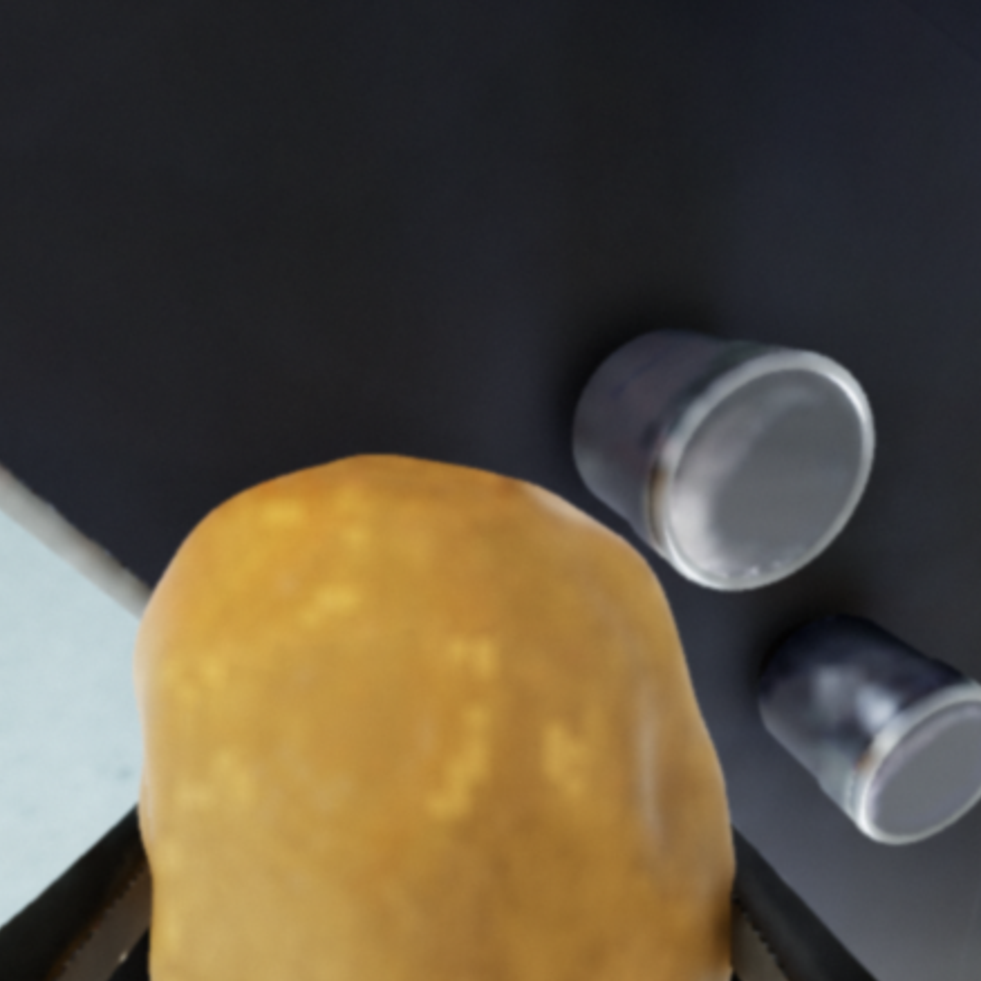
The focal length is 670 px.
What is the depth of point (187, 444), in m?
0.114
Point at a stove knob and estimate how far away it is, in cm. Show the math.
Pixel: (858, 711)
Edge pixels: (819, 783), (942, 661)
Apparent span = √((942 − 819)² + (783 − 661)²) = 173 px
Actual span ≈ 3.7 cm
Distance = focal length × actual span / apparent span = 670 × 3.7 / 173 = 14.3 cm
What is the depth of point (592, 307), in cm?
12.6
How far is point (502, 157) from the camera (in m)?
0.113
